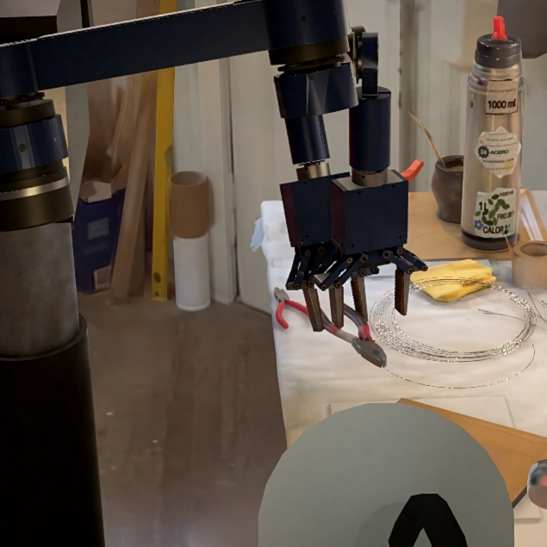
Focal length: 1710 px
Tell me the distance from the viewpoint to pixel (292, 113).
155 cm.

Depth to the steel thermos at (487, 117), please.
238 cm.

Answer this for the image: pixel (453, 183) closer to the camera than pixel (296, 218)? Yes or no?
No.

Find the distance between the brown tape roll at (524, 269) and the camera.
237 cm.

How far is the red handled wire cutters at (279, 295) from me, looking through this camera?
236 cm.

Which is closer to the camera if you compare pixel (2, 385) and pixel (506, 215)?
Pixel (2, 385).

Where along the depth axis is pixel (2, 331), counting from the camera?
206 cm.

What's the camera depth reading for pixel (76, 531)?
220 cm.

